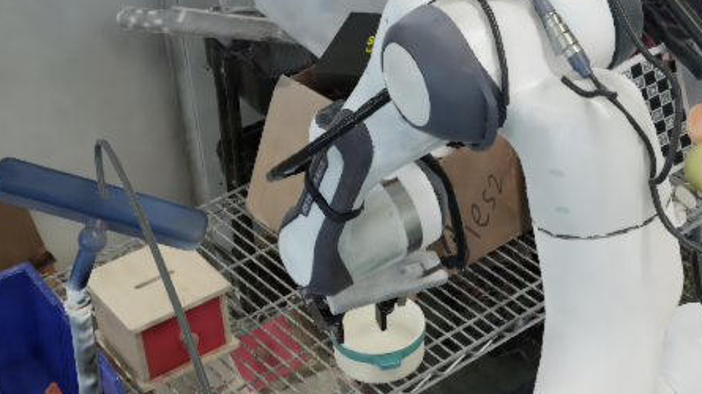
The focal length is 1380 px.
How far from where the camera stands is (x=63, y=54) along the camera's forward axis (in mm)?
2648

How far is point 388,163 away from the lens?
126.4cm

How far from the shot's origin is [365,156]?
1255mm

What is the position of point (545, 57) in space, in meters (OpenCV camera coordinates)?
(0.147, -0.106, 1.046)

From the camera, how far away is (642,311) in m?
1.053

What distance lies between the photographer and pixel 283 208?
2097 millimetres

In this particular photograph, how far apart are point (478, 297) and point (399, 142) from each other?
0.933 metres

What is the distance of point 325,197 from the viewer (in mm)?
1319

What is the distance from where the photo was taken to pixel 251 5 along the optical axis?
8.183ft

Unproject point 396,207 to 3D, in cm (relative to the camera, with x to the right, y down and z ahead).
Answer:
(4.7, 1.0, 140.9)

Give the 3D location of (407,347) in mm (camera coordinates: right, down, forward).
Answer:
(74, 195, 1792)

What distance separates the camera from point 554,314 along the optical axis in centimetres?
108.8

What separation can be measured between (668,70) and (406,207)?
1.537ft

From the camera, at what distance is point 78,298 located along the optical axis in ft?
3.759

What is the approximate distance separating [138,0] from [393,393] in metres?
1.195
